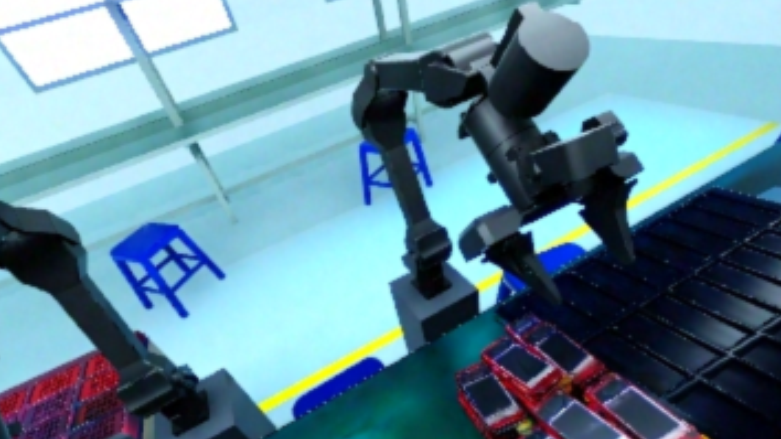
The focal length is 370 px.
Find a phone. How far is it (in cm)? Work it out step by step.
Pixel: (477, 378)
Edge pixels: (471, 366), (513, 432)
Size in pixels = √((513 − 471)² + (432 − 366)²) = 78 px
Physical size ≈ 11.1 cm
Distance from the camera = focal length × physical size ÷ size in pixels = 370 × 11.1 ÷ 78 = 52.7 cm
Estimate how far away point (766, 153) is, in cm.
87.2
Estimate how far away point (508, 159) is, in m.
0.346
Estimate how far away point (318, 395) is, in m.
1.026
